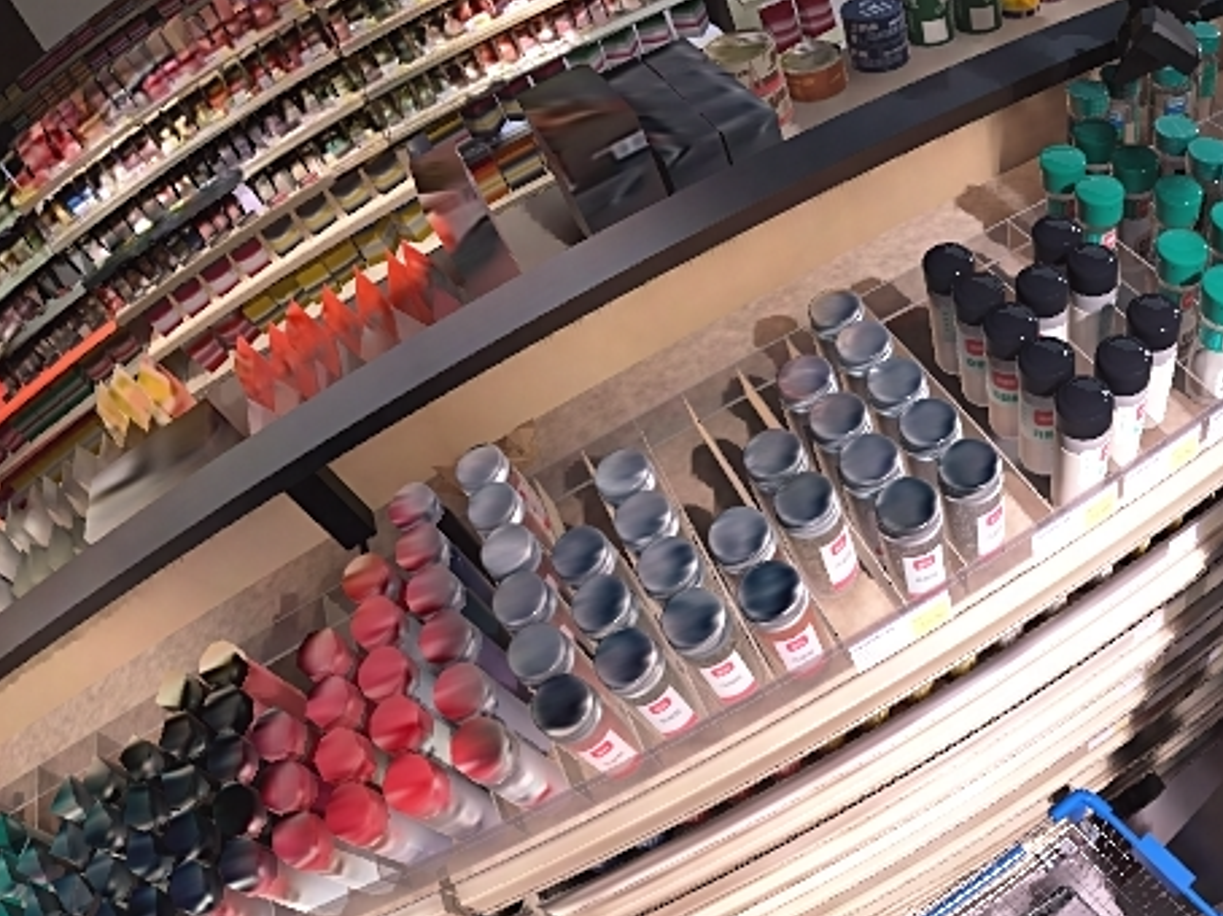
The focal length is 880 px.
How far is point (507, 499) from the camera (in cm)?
62.3
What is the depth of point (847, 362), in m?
0.63
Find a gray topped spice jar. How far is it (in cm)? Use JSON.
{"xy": [796, 502], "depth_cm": 55.8}
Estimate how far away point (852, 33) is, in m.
1.05
